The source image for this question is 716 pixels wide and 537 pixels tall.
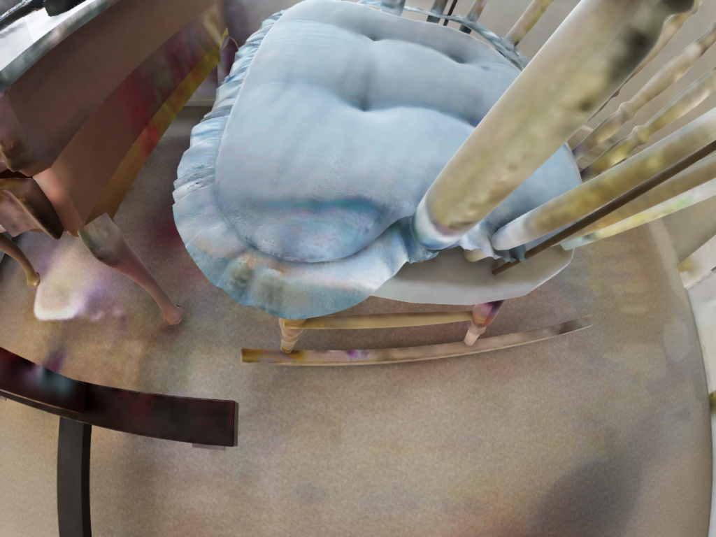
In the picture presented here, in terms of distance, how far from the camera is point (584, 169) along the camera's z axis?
1.020 ft

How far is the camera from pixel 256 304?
194 millimetres

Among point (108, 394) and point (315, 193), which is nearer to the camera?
point (315, 193)

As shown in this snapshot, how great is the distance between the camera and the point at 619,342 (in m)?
0.69

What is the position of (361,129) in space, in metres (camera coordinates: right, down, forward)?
(0.002, -0.105, 0.240)

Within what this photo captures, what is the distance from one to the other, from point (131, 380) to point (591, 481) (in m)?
1.02

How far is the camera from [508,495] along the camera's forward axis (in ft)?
1.68

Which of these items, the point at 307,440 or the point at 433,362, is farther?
the point at 433,362

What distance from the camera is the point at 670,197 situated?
0.15 meters

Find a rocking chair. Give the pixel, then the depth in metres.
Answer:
(625, 198), 0.156 metres

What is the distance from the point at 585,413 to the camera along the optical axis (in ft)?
1.96

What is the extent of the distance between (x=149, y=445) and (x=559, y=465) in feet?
2.73

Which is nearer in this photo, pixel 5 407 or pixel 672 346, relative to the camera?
pixel 5 407

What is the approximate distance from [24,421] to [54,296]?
1.090ft

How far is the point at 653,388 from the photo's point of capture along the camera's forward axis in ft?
2.07

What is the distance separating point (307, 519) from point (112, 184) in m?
0.63

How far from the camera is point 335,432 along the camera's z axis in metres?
0.56

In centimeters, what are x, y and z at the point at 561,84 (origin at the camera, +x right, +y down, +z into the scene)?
(7.1, -6.4, 9.0)
